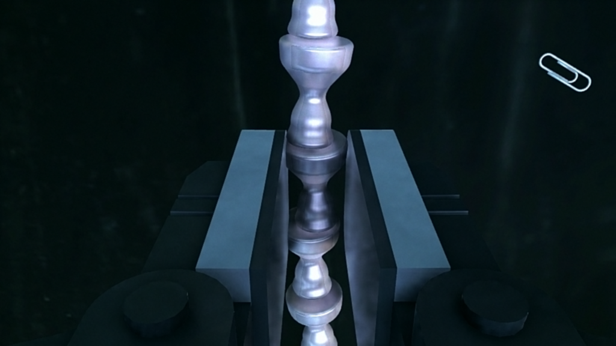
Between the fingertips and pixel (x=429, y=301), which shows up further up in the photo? the fingertips
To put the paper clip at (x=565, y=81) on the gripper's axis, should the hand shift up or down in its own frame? down
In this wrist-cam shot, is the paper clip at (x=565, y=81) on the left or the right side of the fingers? right
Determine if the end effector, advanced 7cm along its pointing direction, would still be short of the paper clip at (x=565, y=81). yes
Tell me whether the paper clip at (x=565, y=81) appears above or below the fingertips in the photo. above
